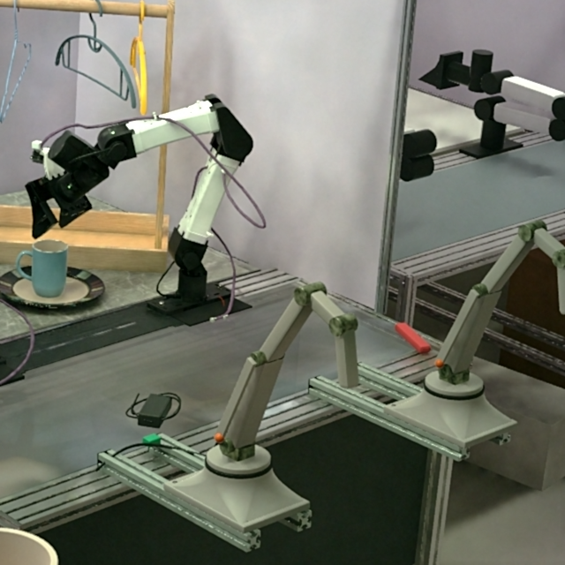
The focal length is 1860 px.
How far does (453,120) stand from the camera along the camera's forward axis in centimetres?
541.0

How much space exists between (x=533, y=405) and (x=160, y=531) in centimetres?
213.1

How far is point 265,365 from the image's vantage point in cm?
295.0

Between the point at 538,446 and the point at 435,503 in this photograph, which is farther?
the point at 538,446

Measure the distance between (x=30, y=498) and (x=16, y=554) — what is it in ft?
0.82

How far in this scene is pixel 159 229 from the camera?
13.760 ft

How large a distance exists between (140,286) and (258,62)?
561 millimetres

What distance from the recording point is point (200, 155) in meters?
4.30

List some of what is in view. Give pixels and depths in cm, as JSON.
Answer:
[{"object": "yellow hanger", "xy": [142, 60], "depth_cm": 398.9}, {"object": "blue-grey hanger", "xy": [101, 44], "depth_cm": 403.2}, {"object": "red rectangular block", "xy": [401, 329], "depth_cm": 390.5}, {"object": "light blue mug", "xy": [48, 253], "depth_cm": 389.0}]

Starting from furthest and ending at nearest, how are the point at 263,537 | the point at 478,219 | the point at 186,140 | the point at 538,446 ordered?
the point at 538,446
the point at 478,219
the point at 186,140
the point at 263,537

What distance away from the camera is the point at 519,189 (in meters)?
4.88

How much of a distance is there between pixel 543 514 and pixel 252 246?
4.673ft

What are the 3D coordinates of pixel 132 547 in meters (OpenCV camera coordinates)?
(-0.273, 0.484, 3.393)

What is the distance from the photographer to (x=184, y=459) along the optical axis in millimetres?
3264

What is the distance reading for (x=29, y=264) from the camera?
4.12 meters

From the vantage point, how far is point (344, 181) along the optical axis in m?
4.02

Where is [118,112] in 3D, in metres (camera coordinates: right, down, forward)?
(-0.394, -0.409, 4.477)

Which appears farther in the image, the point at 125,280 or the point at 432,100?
the point at 432,100
